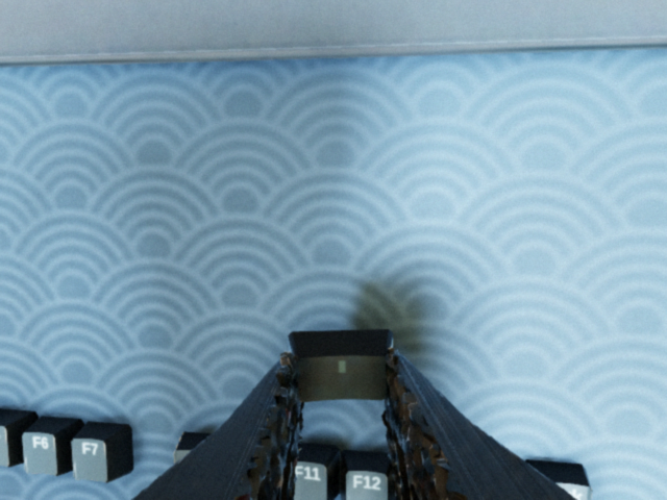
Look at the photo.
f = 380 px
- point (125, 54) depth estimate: 12cm.
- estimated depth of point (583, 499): 11cm.
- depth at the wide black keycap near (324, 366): 9cm.
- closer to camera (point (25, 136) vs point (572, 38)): Point (572, 38).
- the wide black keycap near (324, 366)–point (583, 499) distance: 8cm.
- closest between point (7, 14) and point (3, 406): Point (7, 14).
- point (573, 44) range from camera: 10cm.
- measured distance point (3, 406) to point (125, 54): 13cm.
